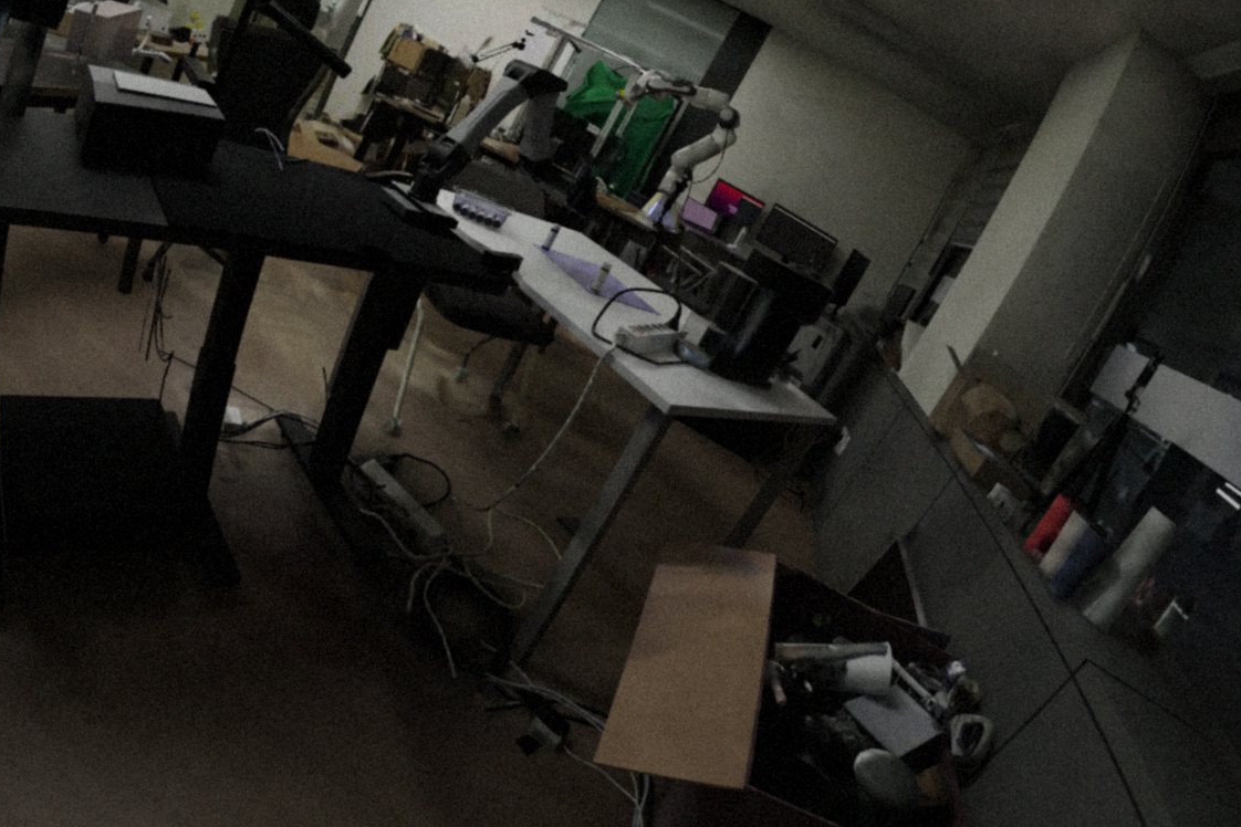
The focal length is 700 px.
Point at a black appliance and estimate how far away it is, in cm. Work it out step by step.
Position in the image: (806, 293)
Edge pixels: (723, 377), (782, 262)
Size in pixels = √((782 - 723)² + (377 - 262)²) = 129 px
True size ≈ 30.0 cm
Depth = focal length · true size / size in pixels = 700 · 30.0 / 129 = 162.8 cm
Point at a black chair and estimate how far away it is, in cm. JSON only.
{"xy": [504, 311], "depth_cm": 222.5}
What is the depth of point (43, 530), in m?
0.988
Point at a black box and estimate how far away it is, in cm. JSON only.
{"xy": [160, 135], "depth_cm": 93.9}
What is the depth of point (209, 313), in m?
2.195
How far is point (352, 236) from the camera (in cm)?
113.1
